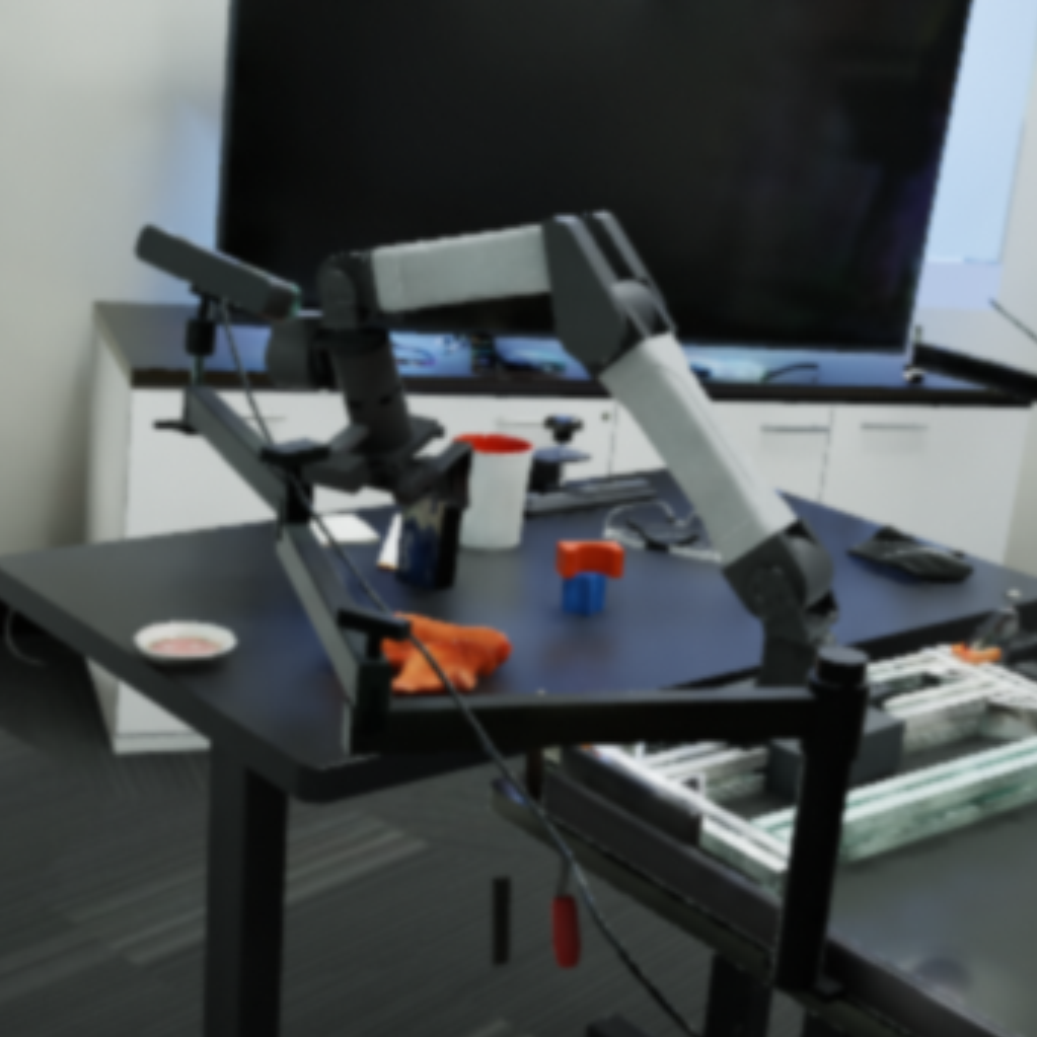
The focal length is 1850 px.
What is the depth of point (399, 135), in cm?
335.3
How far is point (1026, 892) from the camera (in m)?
1.40
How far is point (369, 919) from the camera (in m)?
2.93
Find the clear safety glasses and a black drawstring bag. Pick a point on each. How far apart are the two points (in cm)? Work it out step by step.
Clear safety glasses: pixel (649, 521), depth: about 210.6 cm
Black drawstring bag: pixel (916, 564), depth: about 202.2 cm
Difference across the image: about 29.3 cm
Depth difference = 210.6 - 202.2 = 8.4 cm
Total distance = sqrt(difference across the image^2 + depth difference^2) = sqrt(29.3^2 + 8.4^2) = 30.5 cm
